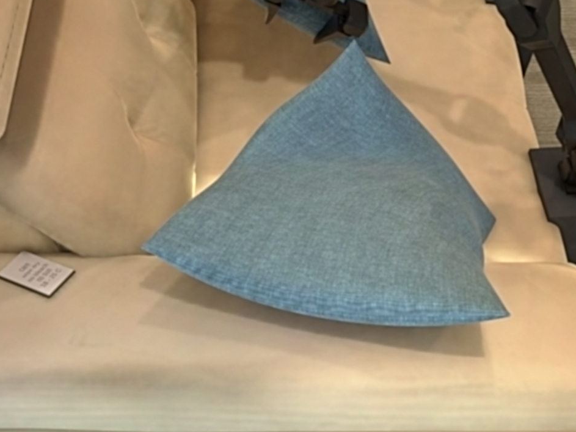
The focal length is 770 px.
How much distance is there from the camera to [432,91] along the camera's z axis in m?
1.396

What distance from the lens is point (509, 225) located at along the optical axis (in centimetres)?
125.4

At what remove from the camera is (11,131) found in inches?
35.52

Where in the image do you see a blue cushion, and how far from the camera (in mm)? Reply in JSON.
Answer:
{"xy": [383, 244], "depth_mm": 930}

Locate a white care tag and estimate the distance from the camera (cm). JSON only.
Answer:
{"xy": [30, 273], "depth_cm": 102.9}

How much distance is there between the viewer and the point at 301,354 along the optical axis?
3.105 ft

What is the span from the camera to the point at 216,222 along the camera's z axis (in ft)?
3.078

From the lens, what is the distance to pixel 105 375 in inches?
36.51

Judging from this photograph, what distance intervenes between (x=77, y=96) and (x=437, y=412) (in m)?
0.609

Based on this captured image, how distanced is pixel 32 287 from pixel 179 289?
0.189 meters

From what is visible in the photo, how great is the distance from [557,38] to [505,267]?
33.3 cm

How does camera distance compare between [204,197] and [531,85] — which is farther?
[531,85]

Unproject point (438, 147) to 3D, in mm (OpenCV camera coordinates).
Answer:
(224, -101, 1130)

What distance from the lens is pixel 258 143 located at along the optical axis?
3.376 feet

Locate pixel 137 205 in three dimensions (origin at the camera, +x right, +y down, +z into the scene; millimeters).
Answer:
(-209, -15, 1076)

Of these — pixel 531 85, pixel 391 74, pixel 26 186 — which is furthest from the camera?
pixel 531 85

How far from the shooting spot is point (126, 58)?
1123mm

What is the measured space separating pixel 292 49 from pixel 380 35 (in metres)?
0.174

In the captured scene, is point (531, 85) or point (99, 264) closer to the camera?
point (99, 264)
